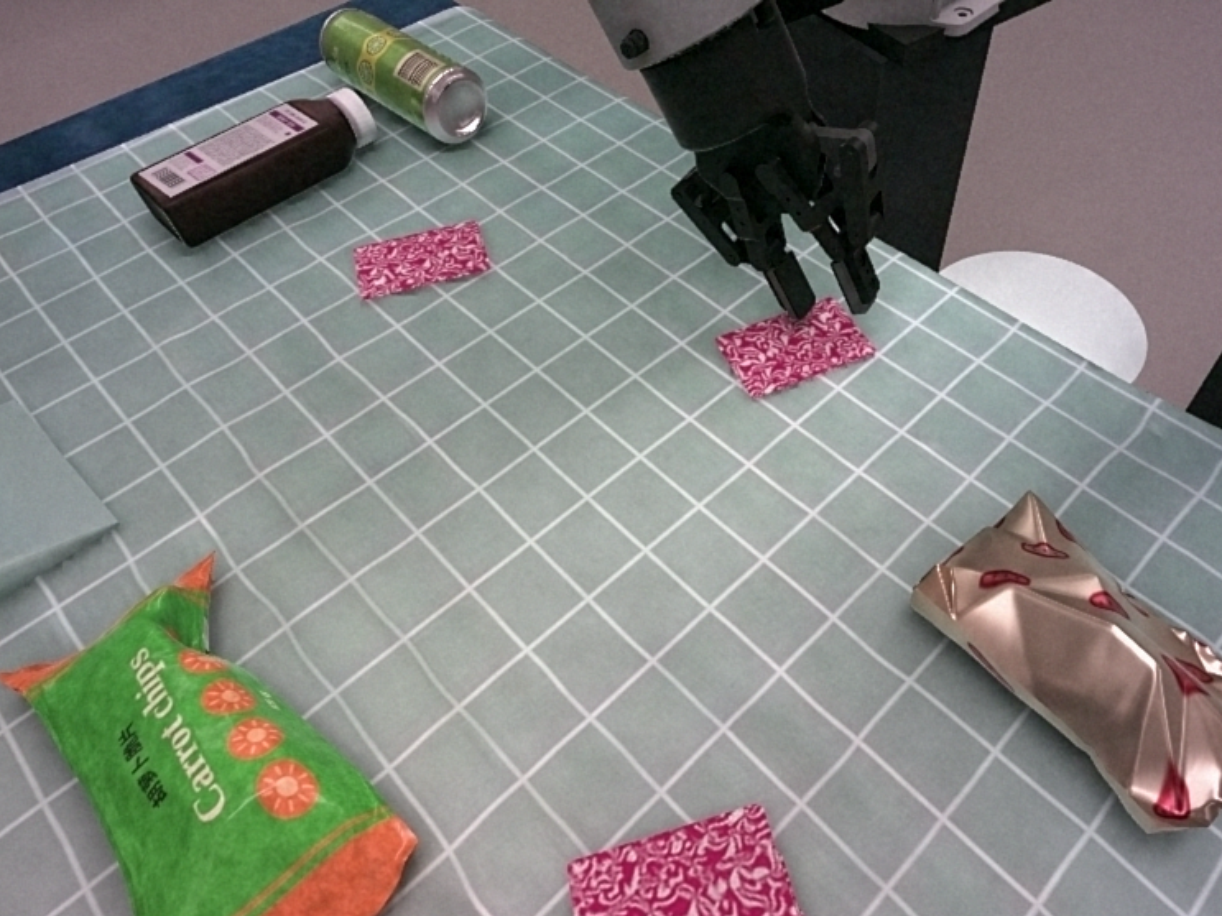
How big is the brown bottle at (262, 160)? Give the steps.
Real size ≈ 14.9 cm
Opposite edges: (153, 216), (346, 119)
Size in the image = sqrt((346 - 153)^2 + (216 - 119)^2) = 216 px
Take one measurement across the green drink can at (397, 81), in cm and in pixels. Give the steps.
Real size ≈ 5.5 cm
Opposite edges: (384, 104), (421, 42)
Size in the image = sqrt((421 - 384)^2 + (104 - 42)^2) = 72 px
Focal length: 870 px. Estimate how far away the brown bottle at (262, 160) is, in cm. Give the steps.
Distance = focal length * real size / size in the image = 870 * 14.9 / 216 = 60.0 cm
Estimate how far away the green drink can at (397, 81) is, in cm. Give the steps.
Distance = focal length * real size / size in the image = 870 * 5.5 / 72 = 66.5 cm
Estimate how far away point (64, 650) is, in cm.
42.7
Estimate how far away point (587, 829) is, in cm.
37.4
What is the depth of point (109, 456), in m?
0.50
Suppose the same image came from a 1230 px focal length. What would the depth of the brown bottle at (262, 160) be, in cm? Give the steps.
Distance = focal length * real size / size in the image = 1230 * 14.9 / 216 = 84.8 cm
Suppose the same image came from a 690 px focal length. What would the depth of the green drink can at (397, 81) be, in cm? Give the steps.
Distance = focal length * real size / size in the image = 690 * 5.5 / 72 = 52.7 cm
